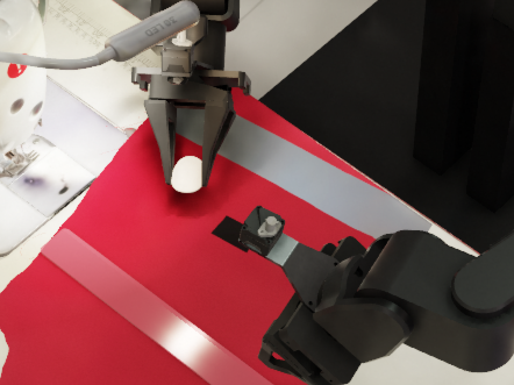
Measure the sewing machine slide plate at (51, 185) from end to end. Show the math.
True size ≈ 6.2 cm
Opposite edges: (28, 203), (76, 162)
Size in the image = √((76 − 28)² + (203 − 162)²) = 63 px
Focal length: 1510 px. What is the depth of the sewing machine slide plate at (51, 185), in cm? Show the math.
Depth = focal length × true size ÷ size in the image = 1510 × 6.2 ÷ 63 = 148.6 cm
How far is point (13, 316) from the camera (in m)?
1.334
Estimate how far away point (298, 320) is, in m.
1.120
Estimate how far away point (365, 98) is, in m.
2.152
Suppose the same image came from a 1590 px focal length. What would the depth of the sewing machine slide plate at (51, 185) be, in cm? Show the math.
Depth = focal length × true size ÷ size in the image = 1590 × 6.2 ÷ 63 = 156.5 cm
